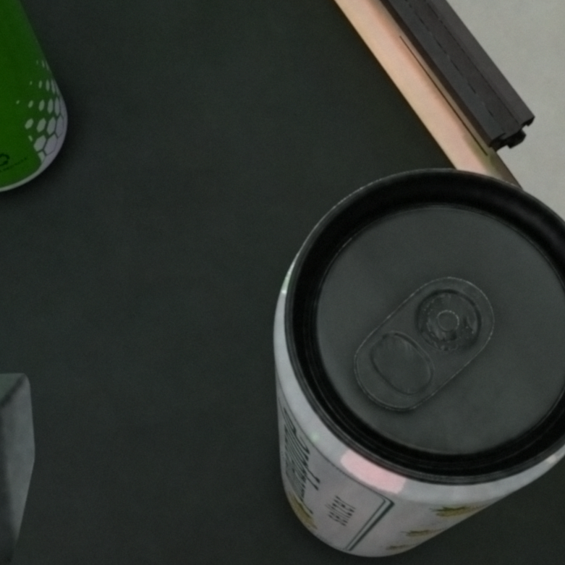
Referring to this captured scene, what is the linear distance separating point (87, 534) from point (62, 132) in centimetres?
13.7

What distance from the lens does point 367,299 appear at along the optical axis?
0.499 ft

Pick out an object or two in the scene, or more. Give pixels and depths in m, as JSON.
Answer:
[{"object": "can", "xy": [469, 398], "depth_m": 0.146}]

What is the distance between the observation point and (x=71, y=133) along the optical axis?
1.103 ft

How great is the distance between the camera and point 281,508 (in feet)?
0.951

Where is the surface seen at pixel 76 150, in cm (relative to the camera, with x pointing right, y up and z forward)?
(-7.4, 4.7, 33.4)

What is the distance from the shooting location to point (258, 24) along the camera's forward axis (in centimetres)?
35.2

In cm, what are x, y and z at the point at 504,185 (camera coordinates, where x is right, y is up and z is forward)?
(3.8, 1.7, 15.5)

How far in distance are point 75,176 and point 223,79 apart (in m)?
0.065

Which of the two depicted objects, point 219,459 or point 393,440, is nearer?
point 393,440

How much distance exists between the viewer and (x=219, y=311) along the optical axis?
0.312m

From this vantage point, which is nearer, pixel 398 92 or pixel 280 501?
pixel 280 501

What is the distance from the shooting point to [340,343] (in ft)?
0.492

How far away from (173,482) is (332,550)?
0.180 ft

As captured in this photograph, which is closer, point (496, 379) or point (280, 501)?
point (496, 379)

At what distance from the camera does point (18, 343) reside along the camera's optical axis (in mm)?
309

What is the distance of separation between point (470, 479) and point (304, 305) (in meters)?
0.039

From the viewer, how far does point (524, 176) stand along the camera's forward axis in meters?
1.261
